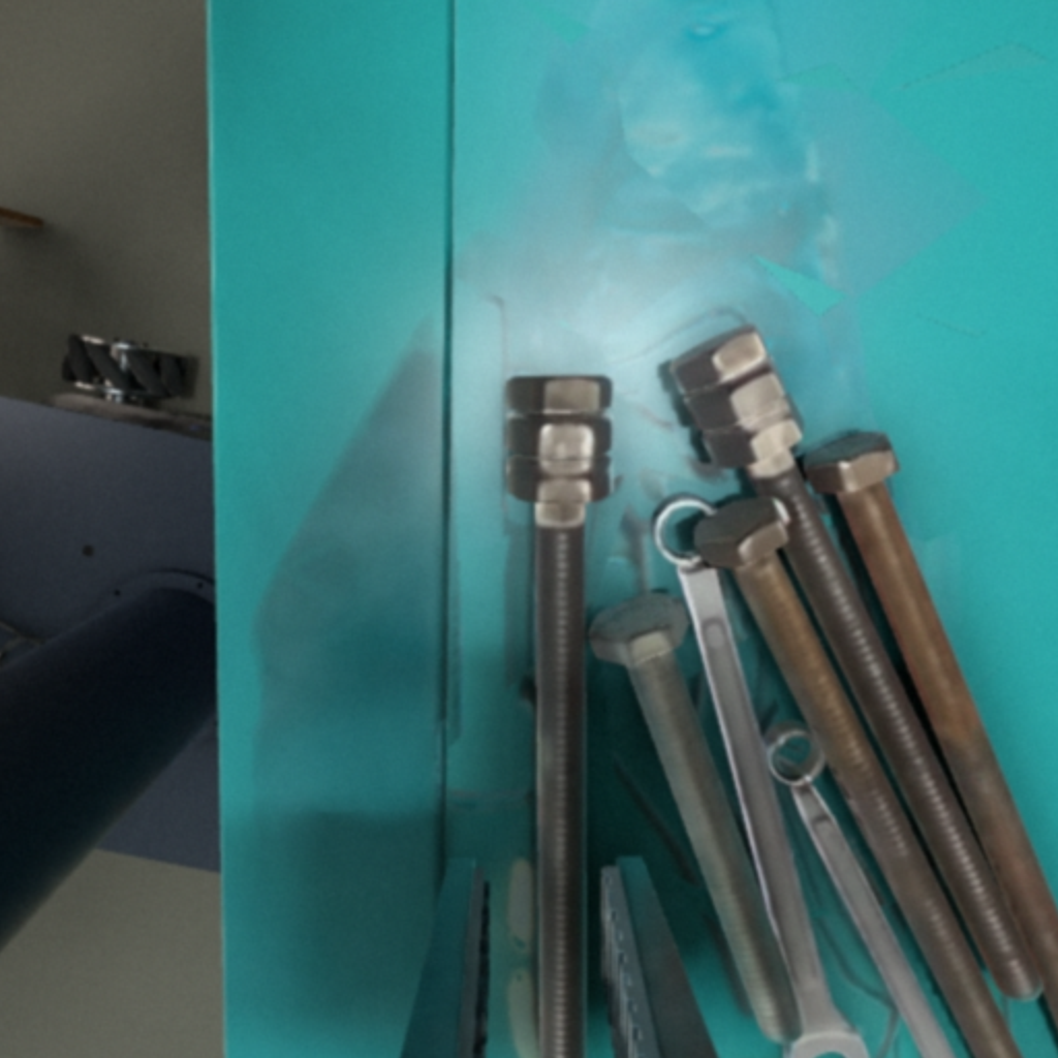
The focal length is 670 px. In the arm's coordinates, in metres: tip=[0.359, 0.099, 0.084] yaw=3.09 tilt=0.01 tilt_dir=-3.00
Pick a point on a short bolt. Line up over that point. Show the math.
Short bolt: pixel (691, 778)
Going straight down, the gripper lands at: (543, 893)
Offset right in the image ~ 0.029 m
Offset up in the image ~ 0.027 m
Image right, in the arm's axes = (cos(yaw), sin(yaw)) = (cos(3.09), sin(3.09)) = (-0.999, 0.052)
Image up, in the arm's axes = (-sin(yaw), cos(yaw)) = (-0.052, -0.999)
Move = offset right * image right + offset up * image up = 0.029 * (-0.999, 0.052) + 0.027 * (-0.052, -0.999) = (-0.030, -0.025) m
Goal = tip + move = (0.359, 0.099) + (-0.030, -0.025) = (0.329, 0.074) m
Length of the move = sqrt((-0.030)**2 + (-0.025)**2) = 0.039 m
Lined up to begin with (within 0.02 m)? 0.039 >= 0.02, so no
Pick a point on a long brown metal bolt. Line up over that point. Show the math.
Long brown metal bolt: pixel (932, 656)
Going straight down, the gripper lands at: (543, 893)
Offset right in the image ~ 0.075 m
Offset up in the image ~ 0.051 m
Image right, in the arm's axes = (cos(yaw), sin(yaw)) = (cos(3.09), sin(3.09)) = (-0.999, 0.052)
Image up, in the arm's axes = (-sin(yaw), cos(yaw)) = (-0.052, -0.999)
Move = offset right * image right + offset up * image up = 0.075 * (-0.999, 0.052) + 0.051 * (-0.052, -0.999) = (-0.078, -0.047) m
Goal = tip + move = (0.359, 0.099) + (-0.078, -0.047) = (0.281, 0.052) m
Length of the move = sqrt((-0.078)**2 + (-0.047)**2) = 0.091 m
Lined up to begin with (within 0.02 m)? 0.091 >= 0.02, so no
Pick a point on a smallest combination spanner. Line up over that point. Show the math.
Smallest combination spanner: pixel (835, 850)
Going straight down, the gripper lands at: (543, 893)
Offset right in the image ~ 0.062 m
Offset up in the image ~ 0.005 m
Image right, in the arm's axes = (cos(yaw), sin(yaw)) = (cos(3.09), sin(3.09)) = (-0.999, 0.052)
Image up, in the arm's axes = (-sin(yaw), cos(yaw)) = (-0.052, -0.999)
Move = offset right * image right + offset up * image up = 0.062 * (-0.999, 0.052) + 0.005 * (-0.052, -0.999) = (-0.062, -0.002) m
Goal = tip + move = (0.359, 0.099) + (-0.062, -0.002) = (0.297, 0.097) m
Length of the move = sqrt((-0.062)**2 + (-0.002)**2) = 0.062 m
Lined up to begin with (within 0.02 m)? 0.062 >= 0.02, so no
